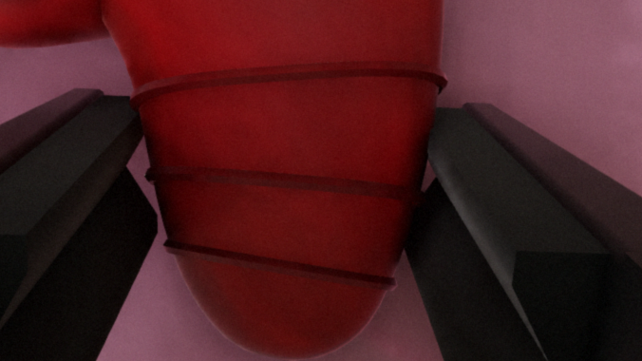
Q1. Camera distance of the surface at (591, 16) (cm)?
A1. It's roughly 14.6cm from the lens.

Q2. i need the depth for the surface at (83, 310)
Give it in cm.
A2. Somewhere near 7.7cm.

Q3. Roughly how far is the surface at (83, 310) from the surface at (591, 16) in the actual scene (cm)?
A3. ~11.5cm

